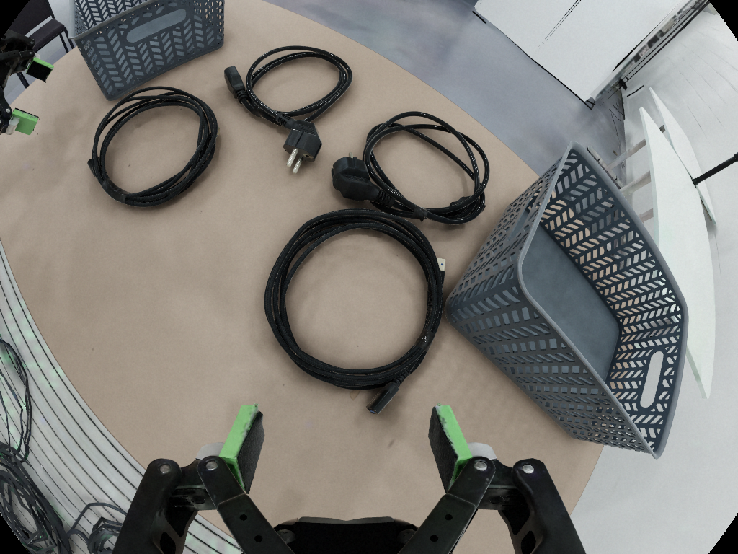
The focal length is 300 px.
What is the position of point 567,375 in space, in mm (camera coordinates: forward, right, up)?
(207, 167, -83)

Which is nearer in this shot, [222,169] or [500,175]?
[222,169]

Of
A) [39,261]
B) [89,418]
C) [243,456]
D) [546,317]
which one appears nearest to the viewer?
[243,456]

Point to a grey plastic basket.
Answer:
(169,24)

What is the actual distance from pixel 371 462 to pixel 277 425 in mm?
92

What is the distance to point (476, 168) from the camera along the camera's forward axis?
321 mm

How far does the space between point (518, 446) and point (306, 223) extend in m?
0.33

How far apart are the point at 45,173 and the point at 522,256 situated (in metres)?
0.55

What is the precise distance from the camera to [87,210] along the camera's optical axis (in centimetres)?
22.8

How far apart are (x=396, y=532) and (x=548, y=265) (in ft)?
1.23

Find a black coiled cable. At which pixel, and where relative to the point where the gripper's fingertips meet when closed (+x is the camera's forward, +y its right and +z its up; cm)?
(282, 336), offset (9.1, -6.0, 2.0)

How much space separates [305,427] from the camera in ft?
0.78

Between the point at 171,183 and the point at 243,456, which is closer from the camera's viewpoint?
the point at 243,456

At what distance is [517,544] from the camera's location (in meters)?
0.07

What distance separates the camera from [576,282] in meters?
0.36

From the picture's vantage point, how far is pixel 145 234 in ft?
0.80

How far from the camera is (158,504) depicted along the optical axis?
62 mm

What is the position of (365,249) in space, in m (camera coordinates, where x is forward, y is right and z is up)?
(0.297, -0.003, 0.027)

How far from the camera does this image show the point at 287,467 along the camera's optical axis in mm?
222
